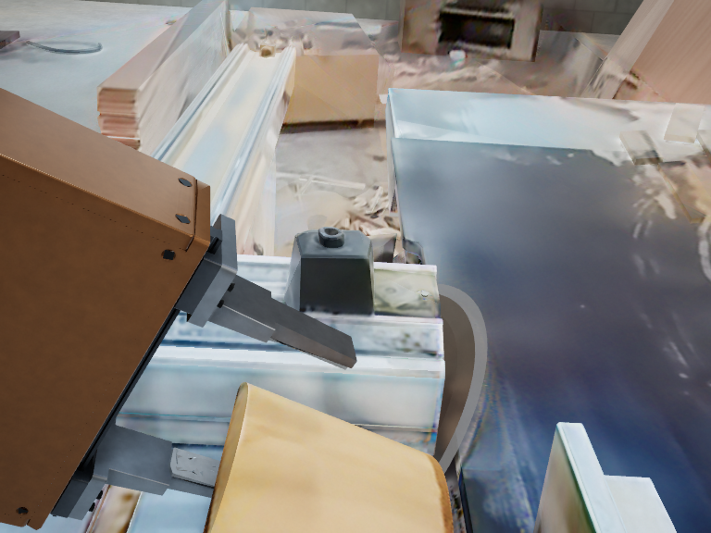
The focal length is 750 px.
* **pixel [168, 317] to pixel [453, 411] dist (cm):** 22
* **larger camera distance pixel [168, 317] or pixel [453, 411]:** pixel [453, 411]
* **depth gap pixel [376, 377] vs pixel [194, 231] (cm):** 14
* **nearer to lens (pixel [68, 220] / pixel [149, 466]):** pixel [68, 220]
